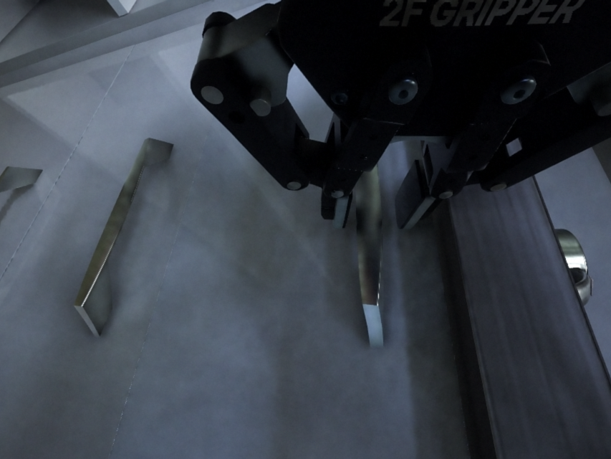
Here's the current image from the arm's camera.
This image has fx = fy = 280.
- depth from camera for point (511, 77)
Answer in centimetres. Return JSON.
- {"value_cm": 6.2}
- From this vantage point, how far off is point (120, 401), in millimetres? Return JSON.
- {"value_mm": 178}
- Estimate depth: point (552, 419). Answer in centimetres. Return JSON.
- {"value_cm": 9.7}
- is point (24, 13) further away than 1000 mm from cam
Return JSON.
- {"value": false}
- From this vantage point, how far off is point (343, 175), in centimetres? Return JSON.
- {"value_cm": 10.8}
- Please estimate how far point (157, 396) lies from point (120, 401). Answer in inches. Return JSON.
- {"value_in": 1.1}
